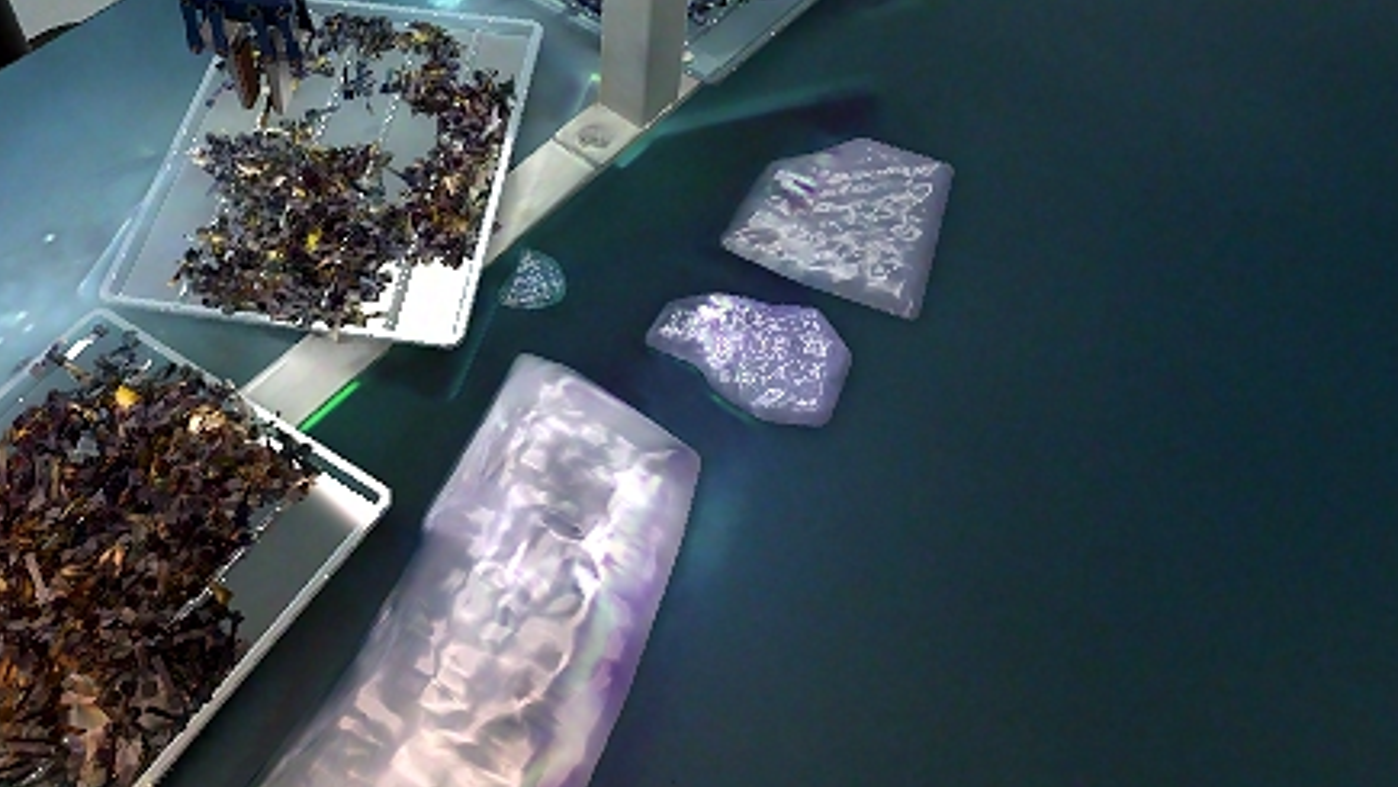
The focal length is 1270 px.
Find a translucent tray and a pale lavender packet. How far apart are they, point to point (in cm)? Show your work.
Translucent tray: pixel (149, 236), depth ≈ 85.4 cm
Pale lavender packet: pixel (882, 255), depth ≈ 85.4 cm
Difference across the image ≈ 49.4 cm
Depth difference = 85.4 - 85.4 = 0.0 cm
Total distance = sqrt(difference across the image^2 + depth difference^2) = sqrt(49.4^2 + 0.0^2) = 49.4 cm
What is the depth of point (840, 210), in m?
0.88
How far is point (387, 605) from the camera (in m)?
0.70
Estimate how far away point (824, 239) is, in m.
0.86
